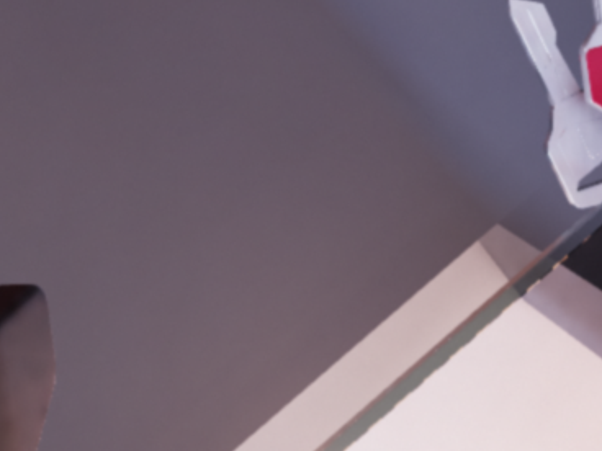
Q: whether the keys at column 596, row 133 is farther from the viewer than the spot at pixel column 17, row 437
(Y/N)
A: Y
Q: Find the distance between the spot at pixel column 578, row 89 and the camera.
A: Around 248 millimetres
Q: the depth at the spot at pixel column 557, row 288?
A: Around 808 millimetres
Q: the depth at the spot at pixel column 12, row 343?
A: Around 103 millimetres
